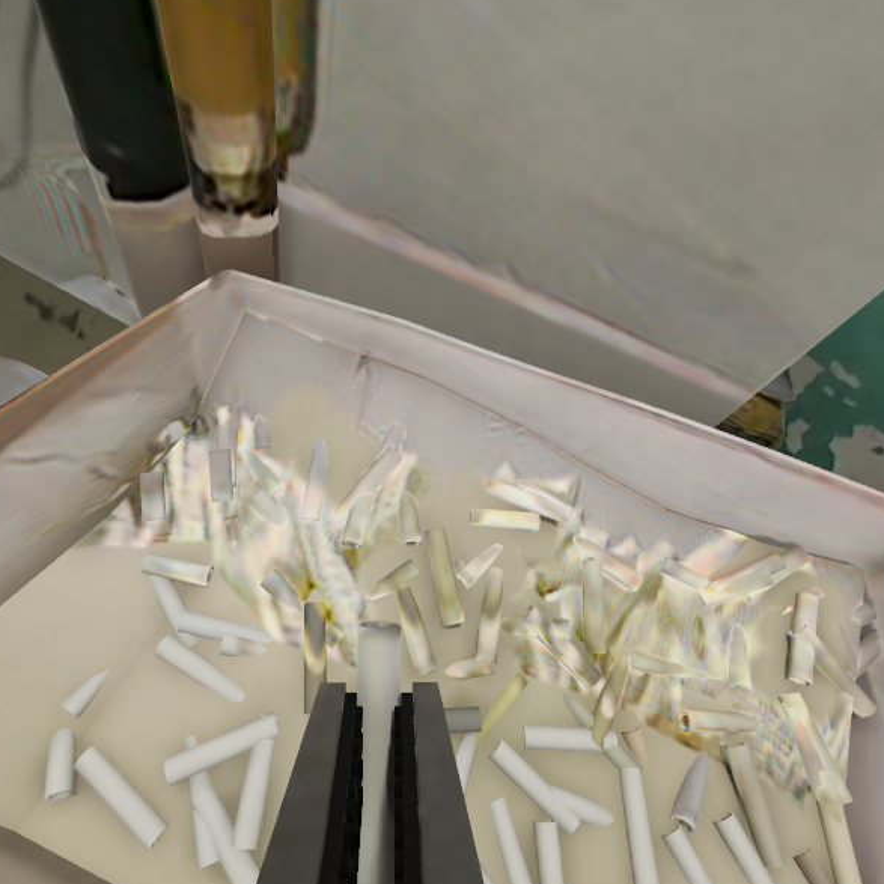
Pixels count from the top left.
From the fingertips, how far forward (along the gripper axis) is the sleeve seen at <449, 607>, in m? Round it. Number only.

0.09

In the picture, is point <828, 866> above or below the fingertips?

below

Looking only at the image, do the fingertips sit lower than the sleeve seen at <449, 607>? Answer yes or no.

yes

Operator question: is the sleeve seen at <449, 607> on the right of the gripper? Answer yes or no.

yes

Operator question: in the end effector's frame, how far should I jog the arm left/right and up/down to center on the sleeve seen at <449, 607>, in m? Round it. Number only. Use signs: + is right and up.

0.02, -0.02

